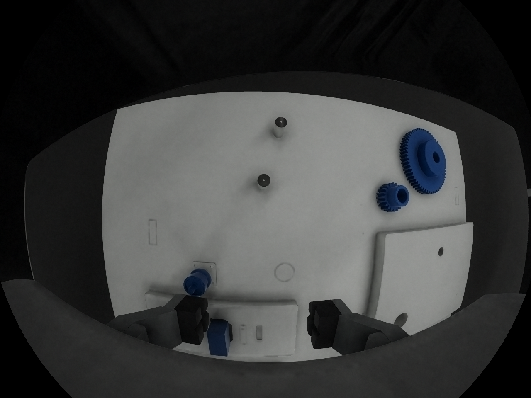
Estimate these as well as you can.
Q: Is the big blue gear located at column 419, row 141 found on the right side of the jaws from the camera's view? Return a boolean.
A: true
Q: Relative to my gripper, is the small blue gear located at column 391, row 201 on the left or the right?
A: right
Q: need to line up on the blue stepped cylinder located at column 202, row 277, how much each way
Use inches.
A: left: 1.3 and up: 0.3
